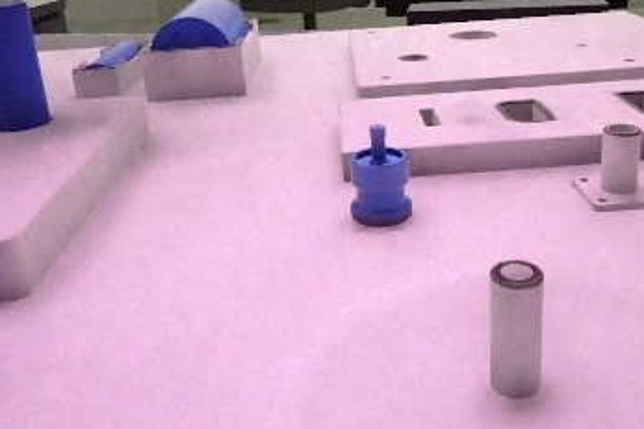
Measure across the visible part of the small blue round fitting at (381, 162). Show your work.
Real size ≈ 2.4 cm
Endpoints: (381, 124), (381, 227)
Size in pixels = 227 - 124 = 103 px
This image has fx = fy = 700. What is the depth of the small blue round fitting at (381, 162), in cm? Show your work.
Distance = focal length · real size / size in pixels = 700 · 2.4 / 103 = 16.3 cm
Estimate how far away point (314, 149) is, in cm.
21.3
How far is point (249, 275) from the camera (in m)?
0.144
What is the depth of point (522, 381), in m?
0.103
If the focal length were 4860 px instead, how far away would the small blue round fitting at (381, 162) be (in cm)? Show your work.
Distance = focal length · real size / size in pixels = 4860 · 2.4 / 103 = 113.2 cm
